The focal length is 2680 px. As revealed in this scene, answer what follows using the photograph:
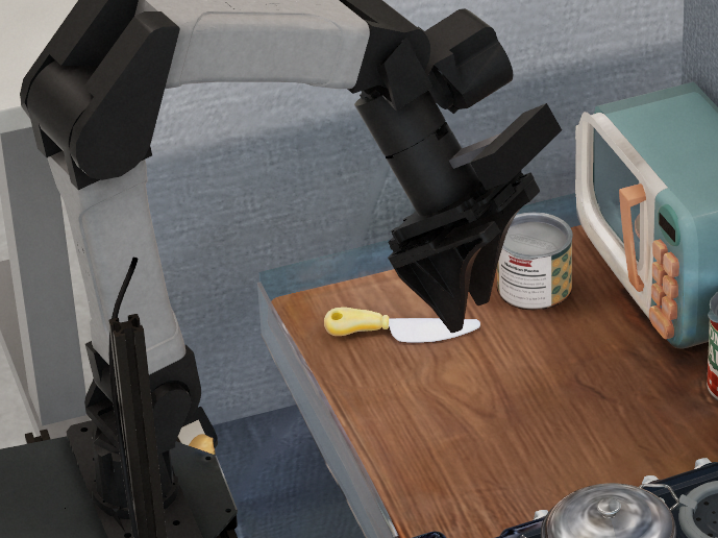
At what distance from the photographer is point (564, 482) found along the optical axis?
213.2cm

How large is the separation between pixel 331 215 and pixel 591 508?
64.4cm

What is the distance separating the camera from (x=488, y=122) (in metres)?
2.540

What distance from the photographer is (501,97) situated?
2.532 meters

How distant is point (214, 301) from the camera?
2541mm

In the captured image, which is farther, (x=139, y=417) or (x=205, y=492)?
(x=205, y=492)

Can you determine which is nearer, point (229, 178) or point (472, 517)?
point (472, 517)

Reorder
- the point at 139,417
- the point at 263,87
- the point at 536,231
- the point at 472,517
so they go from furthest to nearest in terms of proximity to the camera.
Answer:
the point at 263,87
the point at 536,231
the point at 472,517
the point at 139,417

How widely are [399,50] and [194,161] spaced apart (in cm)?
45.3

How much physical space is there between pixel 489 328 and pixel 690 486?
297 mm

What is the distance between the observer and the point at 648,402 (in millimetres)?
2207

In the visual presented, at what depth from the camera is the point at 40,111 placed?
6.409 feet

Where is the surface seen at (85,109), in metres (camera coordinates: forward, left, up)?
(1.913, 0.194, 0.113)

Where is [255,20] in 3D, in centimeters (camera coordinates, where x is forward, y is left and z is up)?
(198.0, 7.6, 18.3)

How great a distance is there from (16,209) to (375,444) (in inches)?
42.04

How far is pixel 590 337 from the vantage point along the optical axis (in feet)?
7.480

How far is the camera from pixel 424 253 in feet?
6.976
